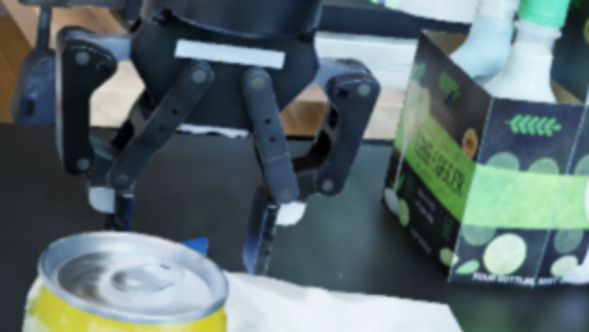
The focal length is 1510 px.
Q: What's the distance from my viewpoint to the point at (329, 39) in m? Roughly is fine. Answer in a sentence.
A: That's 1.14 m.
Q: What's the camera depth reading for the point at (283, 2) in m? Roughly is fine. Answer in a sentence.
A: I'd say 0.62 m.
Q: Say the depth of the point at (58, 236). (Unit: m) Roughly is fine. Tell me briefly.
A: Estimated at 0.79 m.
